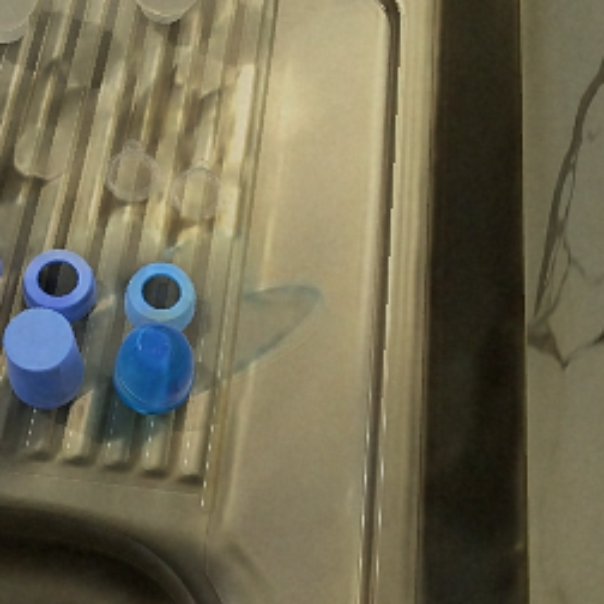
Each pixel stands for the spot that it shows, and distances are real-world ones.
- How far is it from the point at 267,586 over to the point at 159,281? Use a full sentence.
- Measured in 3D, the distance from the point at 267,586 to the point at 159,281 is 202 mm.
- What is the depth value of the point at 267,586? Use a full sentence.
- The estimated depth of the point at 267,586 from the camera is 517 mm.
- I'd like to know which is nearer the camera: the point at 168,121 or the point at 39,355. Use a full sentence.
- Weighing the point at 168,121 against the point at 39,355 for camera distance, the nearer is the point at 39,355.
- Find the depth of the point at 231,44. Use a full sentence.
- The scene depth at the point at 231,44 is 671 mm.
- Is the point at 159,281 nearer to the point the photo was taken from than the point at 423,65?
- Yep.
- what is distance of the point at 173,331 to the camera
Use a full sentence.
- In camera coordinates, the point at 173,331 has a depth of 513 mm.
